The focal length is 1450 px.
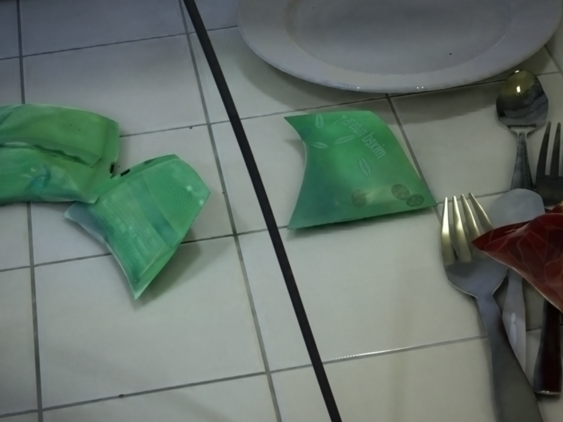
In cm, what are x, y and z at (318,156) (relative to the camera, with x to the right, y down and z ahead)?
(2.1, -3.1, 82.1)

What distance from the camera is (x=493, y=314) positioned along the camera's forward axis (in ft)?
2.352

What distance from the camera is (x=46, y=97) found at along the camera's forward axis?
92.1 cm

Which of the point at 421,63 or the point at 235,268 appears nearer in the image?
the point at 235,268

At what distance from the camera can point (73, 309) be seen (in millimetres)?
756

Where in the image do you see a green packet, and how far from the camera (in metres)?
(164,209), 0.768 metres

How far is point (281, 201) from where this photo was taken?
2.686ft

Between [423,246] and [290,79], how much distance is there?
0.188 meters

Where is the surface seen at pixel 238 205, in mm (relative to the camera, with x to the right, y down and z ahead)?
(-24, -3, 819)

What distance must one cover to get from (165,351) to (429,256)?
15.2 cm

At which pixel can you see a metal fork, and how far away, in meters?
[519,400], 0.672 meters

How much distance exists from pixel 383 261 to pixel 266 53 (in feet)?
0.611

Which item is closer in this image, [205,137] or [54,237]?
[54,237]

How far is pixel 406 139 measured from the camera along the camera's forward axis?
2.828 ft

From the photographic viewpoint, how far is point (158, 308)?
0.753 meters

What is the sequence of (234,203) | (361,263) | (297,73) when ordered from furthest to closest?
(297,73) > (234,203) > (361,263)

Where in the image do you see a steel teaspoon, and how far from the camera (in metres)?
[527,100], 0.873 metres

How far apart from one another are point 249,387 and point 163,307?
0.250ft

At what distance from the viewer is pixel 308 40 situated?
3.062 feet

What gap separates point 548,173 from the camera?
2.704ft
